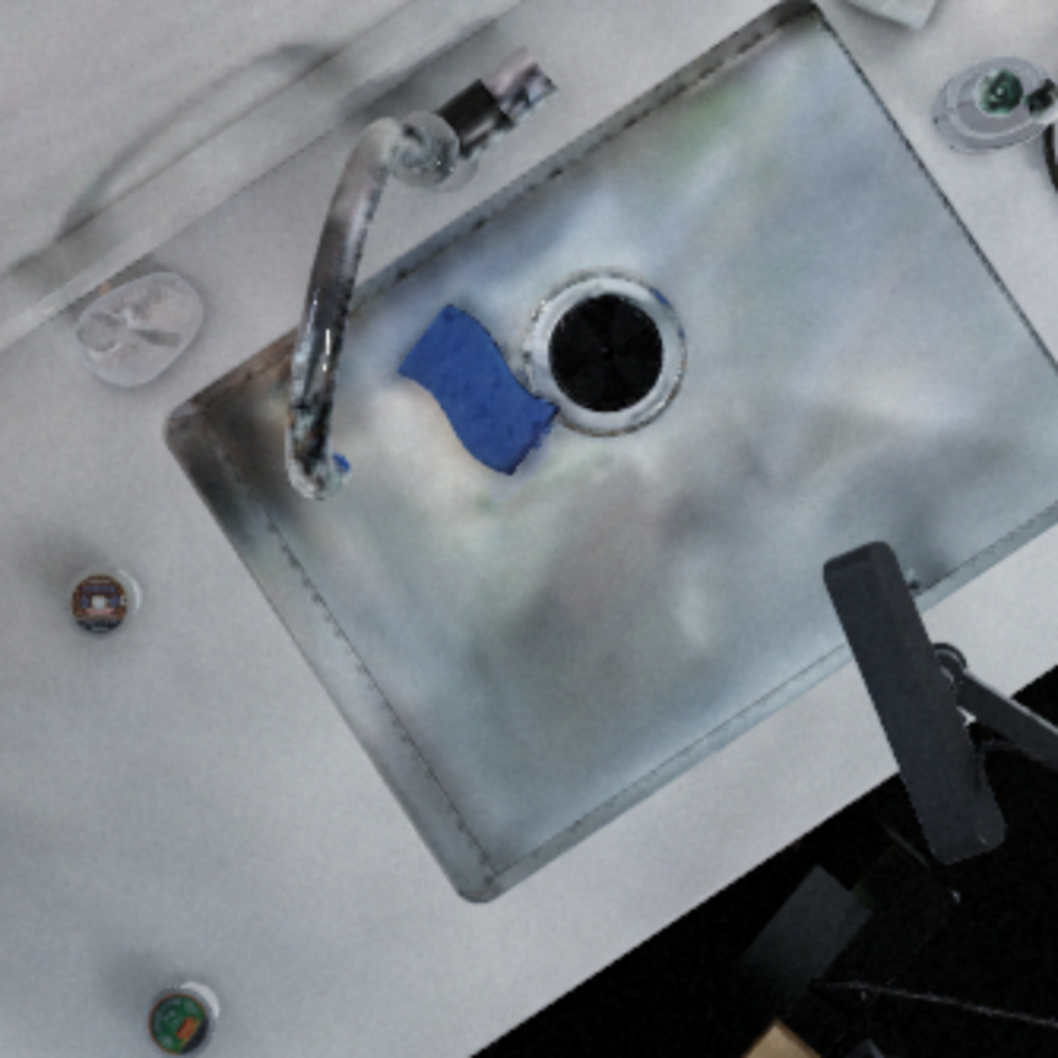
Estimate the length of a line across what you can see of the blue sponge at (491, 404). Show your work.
Physical size ~ 11.6 cm
Opposite edges: (424, 334), (531, 447)
Apparent size = sqrt((531 - 424)**2 + (447 - 334)**2) = 156 px
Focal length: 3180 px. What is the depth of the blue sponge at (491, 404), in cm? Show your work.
Distance from the camera = focal length * physical size / apparent size = 3180 * 11.6 / 156 = 236.5 cm
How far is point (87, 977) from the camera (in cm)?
222.6
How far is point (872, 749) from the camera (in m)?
2.21
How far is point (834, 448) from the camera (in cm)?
238.7
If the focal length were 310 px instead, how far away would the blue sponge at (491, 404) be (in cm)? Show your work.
Distance from the camera = focal length * physical size / apparent size = 310 * 11.6 / 156 = 23.1 cm
